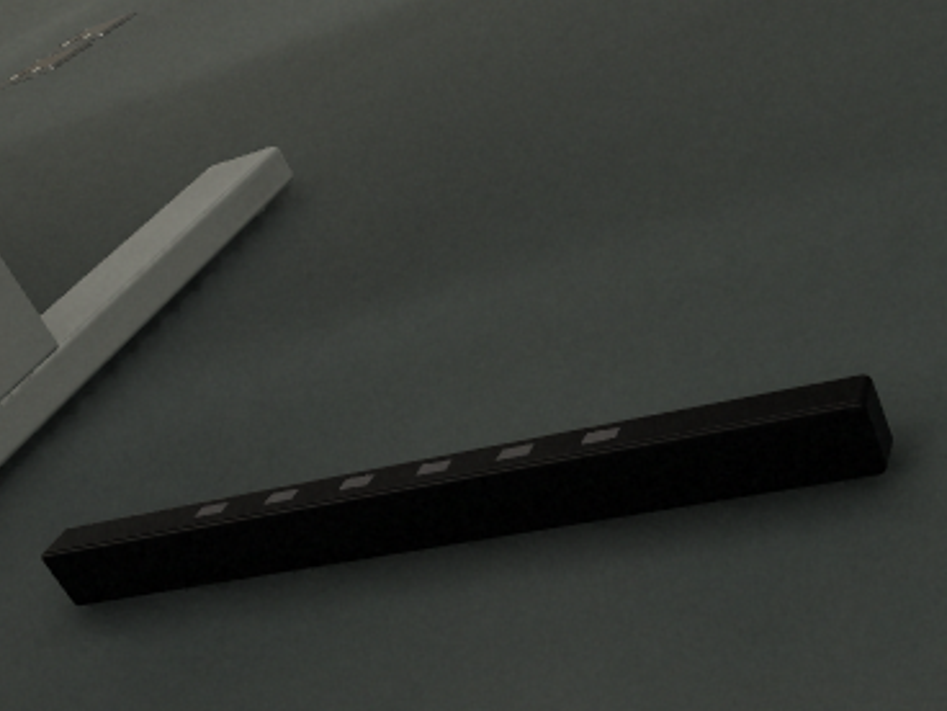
The power strip measures 2.9cm across.
